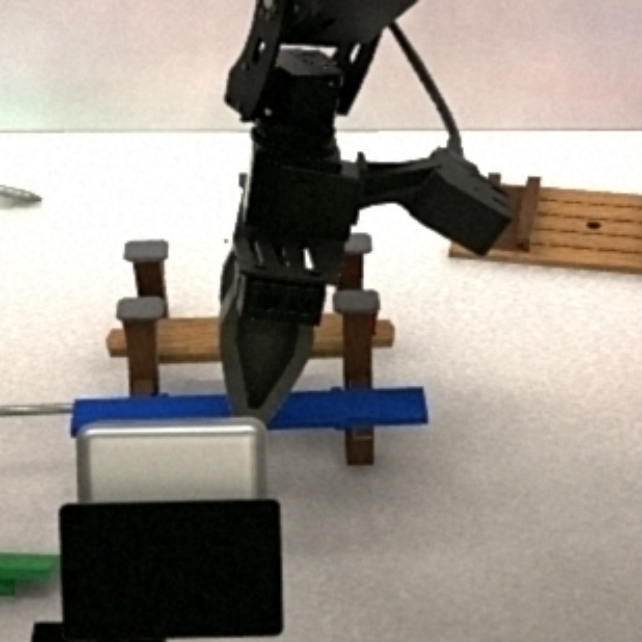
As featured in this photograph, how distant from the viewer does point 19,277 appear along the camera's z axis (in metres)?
1.030

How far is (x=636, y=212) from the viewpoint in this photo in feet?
3.525

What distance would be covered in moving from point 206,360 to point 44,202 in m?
0.298

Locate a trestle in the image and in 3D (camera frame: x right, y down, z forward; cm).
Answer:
(152, 269), at (-9.9, -3.0, 88.9)

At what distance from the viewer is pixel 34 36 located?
1.163 metres

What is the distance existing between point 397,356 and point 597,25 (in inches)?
13.74

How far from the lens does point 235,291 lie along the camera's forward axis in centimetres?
73.7

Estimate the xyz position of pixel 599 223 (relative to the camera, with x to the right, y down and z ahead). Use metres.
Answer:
(0.194, -0.067, 1.063)

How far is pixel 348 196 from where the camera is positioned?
2.445 feet

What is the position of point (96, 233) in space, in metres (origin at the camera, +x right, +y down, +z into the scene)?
(-0.159, -0.062, 1.076)

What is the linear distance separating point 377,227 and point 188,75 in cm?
21.2

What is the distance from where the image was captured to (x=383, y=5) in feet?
2.263

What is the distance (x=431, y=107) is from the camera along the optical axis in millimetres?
1185

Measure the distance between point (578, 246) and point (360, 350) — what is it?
26.1 cm

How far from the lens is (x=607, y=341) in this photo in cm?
95.5
